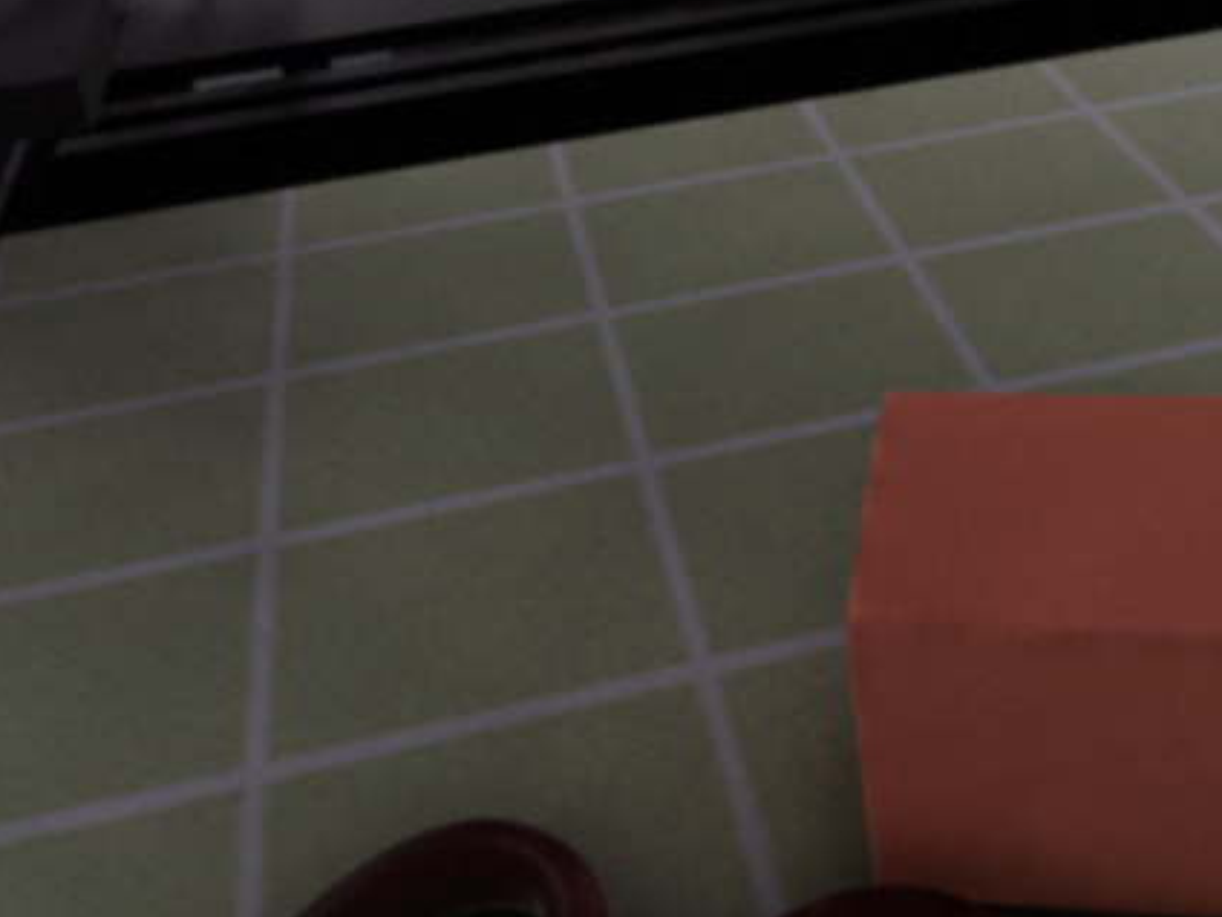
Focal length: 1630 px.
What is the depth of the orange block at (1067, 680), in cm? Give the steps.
Physical span ≈ 4.6 cm
Opposite edges: (1054, 908), (1084, 395)
Apparent span = √((1084 − 1054)² + (908 − 395)²) = 514 px
Distance = focal length × physical span ÷ apparent span = 1630 × 4.6 ÷ 514 = 14.6 cm
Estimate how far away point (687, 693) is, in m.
0.173
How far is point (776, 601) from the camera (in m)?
0.184
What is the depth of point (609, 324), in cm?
24.0
